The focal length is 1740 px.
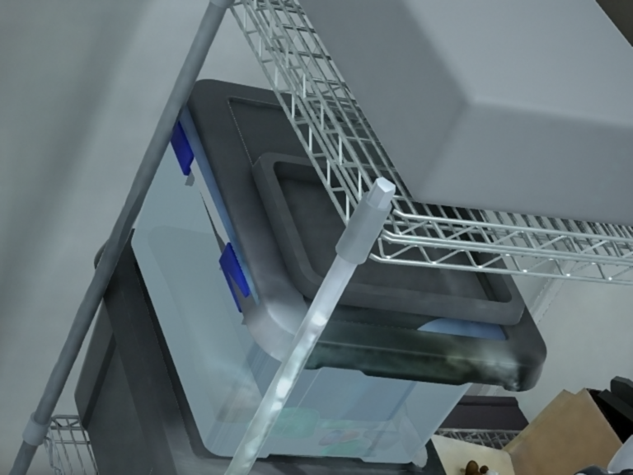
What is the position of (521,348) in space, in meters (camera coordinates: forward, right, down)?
(2.294, 0.270, 0.146)

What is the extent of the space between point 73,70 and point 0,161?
0.213 meters

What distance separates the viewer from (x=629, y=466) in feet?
8.324

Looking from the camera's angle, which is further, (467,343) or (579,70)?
(467,343)

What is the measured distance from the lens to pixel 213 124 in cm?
240.1

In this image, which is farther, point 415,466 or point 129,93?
point 129,93

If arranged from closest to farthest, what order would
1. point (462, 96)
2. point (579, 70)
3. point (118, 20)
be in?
1. point (462, 96)
2. point (579, 70)
3. point (118, 20)

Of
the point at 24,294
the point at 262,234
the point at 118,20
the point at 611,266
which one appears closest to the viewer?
the point at 262,234

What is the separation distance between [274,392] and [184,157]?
476 millimetres

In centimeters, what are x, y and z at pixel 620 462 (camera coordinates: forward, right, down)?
(255.3, 44.5, 32.9)

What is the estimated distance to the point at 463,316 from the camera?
7.489 feet

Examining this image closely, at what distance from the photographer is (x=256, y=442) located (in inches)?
81.27

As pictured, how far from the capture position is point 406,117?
1.943m

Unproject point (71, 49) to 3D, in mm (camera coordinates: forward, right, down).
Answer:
(2876, -405, -311)

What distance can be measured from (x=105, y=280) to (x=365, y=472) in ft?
1.528

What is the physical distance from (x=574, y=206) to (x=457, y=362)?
12.36 inches

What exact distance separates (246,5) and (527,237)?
501mm

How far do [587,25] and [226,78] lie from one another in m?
1.054

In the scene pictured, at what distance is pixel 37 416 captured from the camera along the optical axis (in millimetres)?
2661

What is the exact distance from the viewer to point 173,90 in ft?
7.680

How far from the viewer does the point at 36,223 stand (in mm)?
3106

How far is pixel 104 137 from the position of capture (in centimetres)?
303.1

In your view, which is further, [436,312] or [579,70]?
[436,312]
